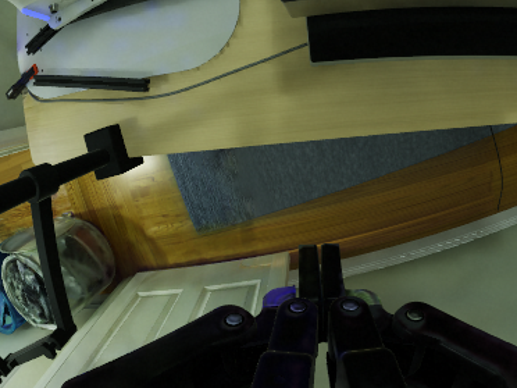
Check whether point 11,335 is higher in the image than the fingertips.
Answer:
no
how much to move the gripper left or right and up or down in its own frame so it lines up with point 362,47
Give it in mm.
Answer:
61 mm right, then 110 mm up
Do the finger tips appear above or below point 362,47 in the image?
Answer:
below
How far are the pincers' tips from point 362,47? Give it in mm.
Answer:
298 mm
